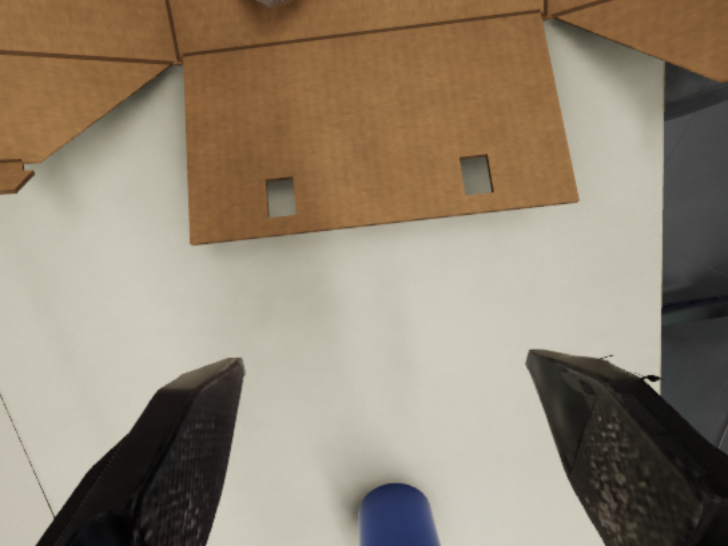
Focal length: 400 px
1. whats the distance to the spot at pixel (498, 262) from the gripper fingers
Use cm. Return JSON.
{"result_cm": 15.0}
